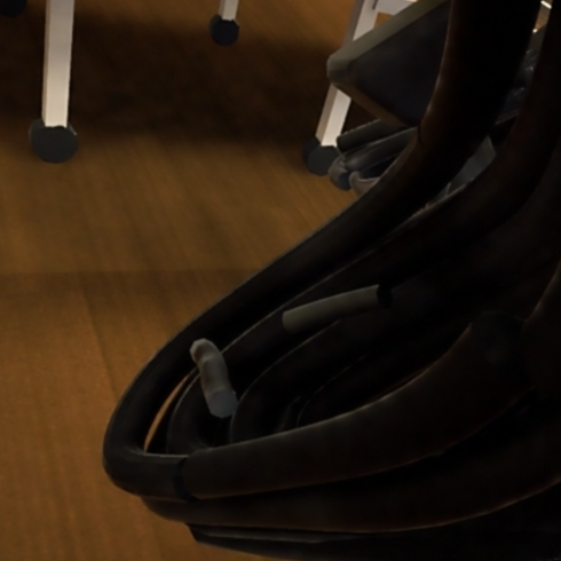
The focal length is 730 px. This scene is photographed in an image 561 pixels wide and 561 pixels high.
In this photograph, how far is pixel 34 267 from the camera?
1.226 metres

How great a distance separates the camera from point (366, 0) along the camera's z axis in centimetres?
152.1

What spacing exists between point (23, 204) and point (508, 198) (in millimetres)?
1367

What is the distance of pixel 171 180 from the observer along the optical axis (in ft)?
5.136

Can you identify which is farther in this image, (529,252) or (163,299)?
(163,299)

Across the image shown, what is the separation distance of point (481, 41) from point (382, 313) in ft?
0.216

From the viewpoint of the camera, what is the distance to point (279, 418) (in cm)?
18.1

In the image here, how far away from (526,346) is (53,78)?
1449 mm

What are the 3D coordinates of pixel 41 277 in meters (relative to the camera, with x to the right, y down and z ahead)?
(-0.387, -0.003, 1.209)

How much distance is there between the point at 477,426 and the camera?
0.073 metres

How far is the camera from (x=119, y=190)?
1.482 meters

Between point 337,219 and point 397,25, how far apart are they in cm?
8.6

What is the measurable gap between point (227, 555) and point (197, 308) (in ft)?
1.565

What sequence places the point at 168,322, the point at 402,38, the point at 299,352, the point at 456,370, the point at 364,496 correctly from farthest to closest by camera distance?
the point at 168,322 > the point at 402,38 > the point at 299,352 > the point at 364,496 > the point at 456,370

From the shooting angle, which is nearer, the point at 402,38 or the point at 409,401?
the point at 409,401

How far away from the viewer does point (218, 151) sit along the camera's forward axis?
5.659ft

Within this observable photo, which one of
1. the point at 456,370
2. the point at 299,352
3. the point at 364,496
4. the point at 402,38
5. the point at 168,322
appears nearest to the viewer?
the point at 456,370

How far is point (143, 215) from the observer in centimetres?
143.1

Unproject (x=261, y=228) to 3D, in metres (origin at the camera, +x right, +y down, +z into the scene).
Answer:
(-0.038, -0.105, 1.502)

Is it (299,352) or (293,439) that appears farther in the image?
(299,352)

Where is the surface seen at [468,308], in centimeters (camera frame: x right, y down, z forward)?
(3.1, 0.5, 12.0)

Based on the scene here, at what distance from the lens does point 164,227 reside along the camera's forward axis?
1417 mm

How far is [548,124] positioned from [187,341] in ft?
0.331
